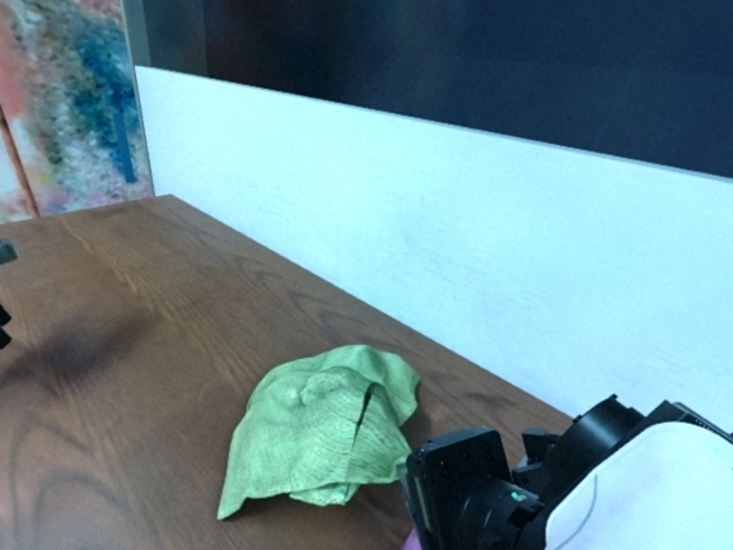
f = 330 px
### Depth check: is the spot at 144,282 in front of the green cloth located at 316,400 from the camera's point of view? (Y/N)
N

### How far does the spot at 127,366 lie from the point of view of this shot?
476 mm

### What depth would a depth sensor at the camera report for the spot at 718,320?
458 mm

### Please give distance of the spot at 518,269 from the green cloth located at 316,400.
377 mm

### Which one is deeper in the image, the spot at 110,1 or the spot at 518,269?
the spot at 110,1

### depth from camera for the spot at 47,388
416 mm

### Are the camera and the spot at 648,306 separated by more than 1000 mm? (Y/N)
N

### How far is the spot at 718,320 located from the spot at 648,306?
61 mm

